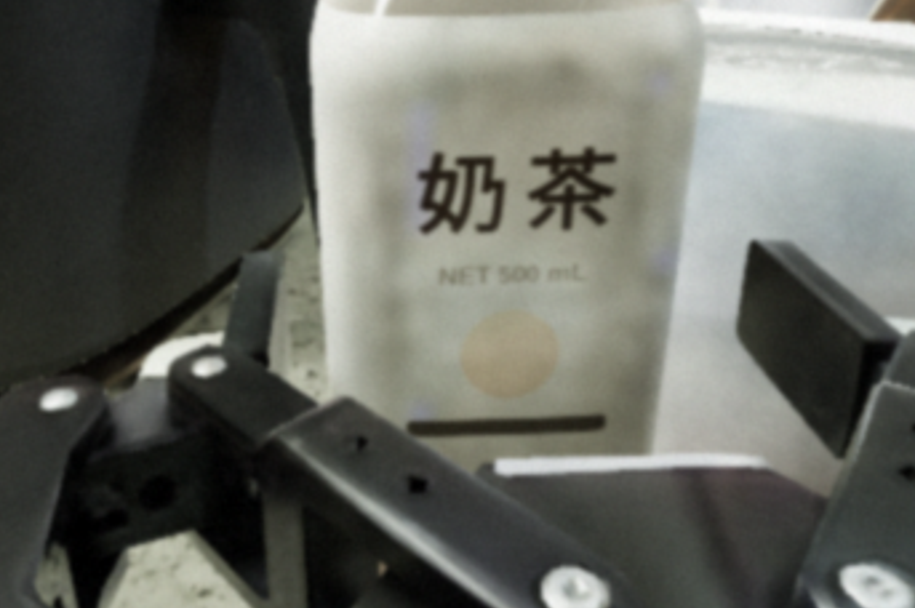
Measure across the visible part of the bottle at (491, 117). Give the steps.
Actual span ≈ 5.4 cm
Edge pixels: (315, 126), (698, 108)
Span in pixels = √((698 - 315)² + (126 - 108)²) = 383 px
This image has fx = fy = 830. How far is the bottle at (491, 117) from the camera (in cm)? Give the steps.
Distance = focal length × actual span / span in pixels = 830 × 5.4 / 383 = 11.7 cm
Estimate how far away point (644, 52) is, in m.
0.111
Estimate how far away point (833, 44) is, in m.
0.244
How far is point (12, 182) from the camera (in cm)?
26.3
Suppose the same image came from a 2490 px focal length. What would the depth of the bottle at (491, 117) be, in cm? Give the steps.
Distance = focal length × actual span / span in pixels = 2490 × 5.4 / 383 = 35.1 cm
